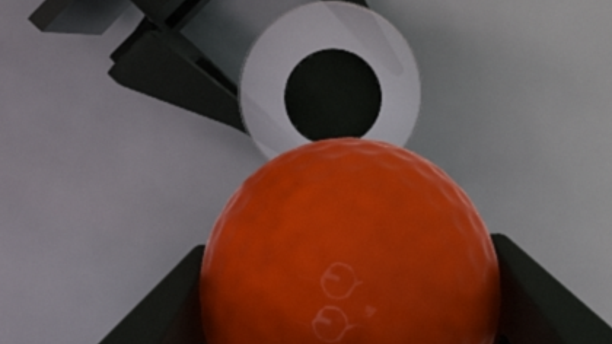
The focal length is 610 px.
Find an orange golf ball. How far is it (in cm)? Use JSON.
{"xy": [297, 299], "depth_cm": 7.0}
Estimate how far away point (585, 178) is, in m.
0.289
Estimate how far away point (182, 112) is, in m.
0.286
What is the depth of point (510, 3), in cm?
28.4
